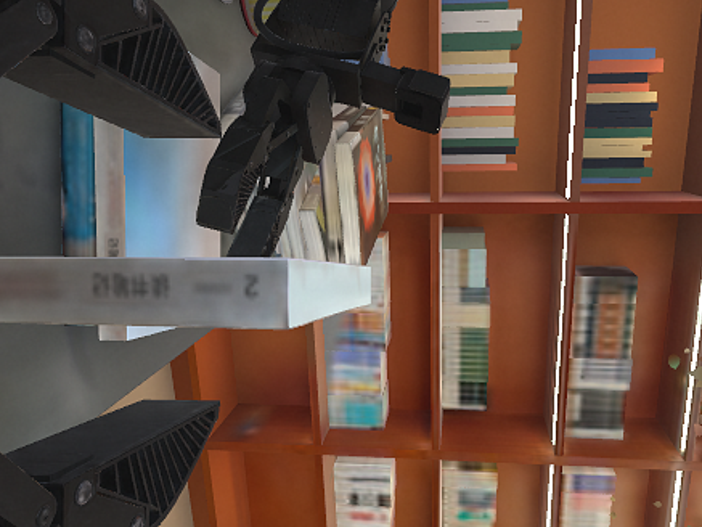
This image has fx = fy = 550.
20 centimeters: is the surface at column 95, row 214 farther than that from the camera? yes
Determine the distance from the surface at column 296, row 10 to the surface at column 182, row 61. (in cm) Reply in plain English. The real-world distance between the surface at column 296, row 10 and the surface at column 182, row 61 is approximately 38.6 centimeters.
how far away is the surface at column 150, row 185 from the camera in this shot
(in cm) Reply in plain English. In this image, the depth of the surface at column 150, row 185 is roughly 43.5 centimeters.
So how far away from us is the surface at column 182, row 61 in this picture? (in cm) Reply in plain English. In camera coordinates, the surface at column 182, row 61 has a depth of 15.9 centimeters.
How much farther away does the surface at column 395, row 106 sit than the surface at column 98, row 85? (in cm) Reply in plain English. The depth of the surface at column 395, row 106 exceeds that of the surface at column 98, row 85 by 34.2 centimeters.
